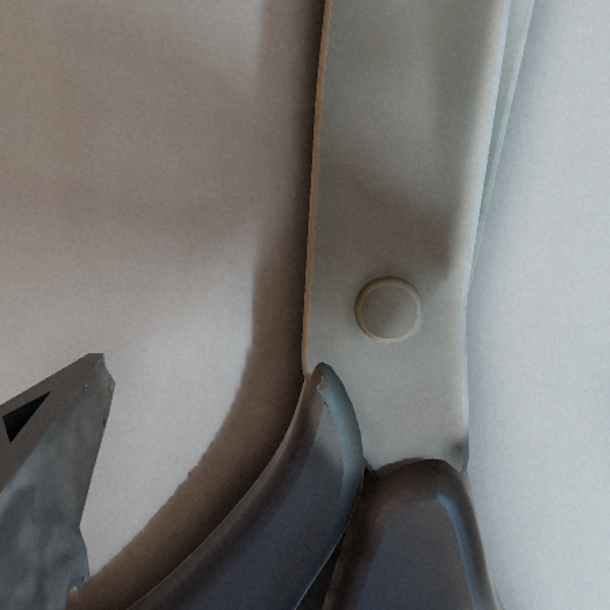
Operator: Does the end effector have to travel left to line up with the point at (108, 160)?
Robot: Yes
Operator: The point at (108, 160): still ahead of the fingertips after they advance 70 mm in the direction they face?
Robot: No
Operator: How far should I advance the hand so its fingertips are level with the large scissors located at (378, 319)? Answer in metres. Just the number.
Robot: 0.02
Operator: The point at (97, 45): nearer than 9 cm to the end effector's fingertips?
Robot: Yes
